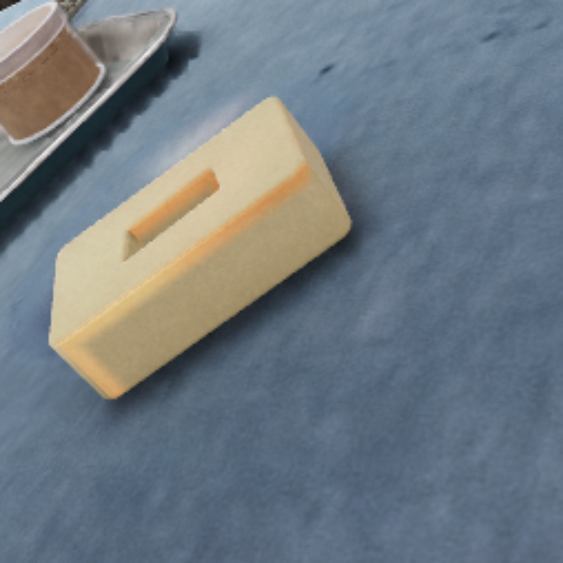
- the pale yellow block at <251, 227> or the round container nearer to camera
- The pale yellow block
- Measure the pale yellow block at <251, 227> for me, longest side. (in metres) No need to be exact.
- Around 0.11 m
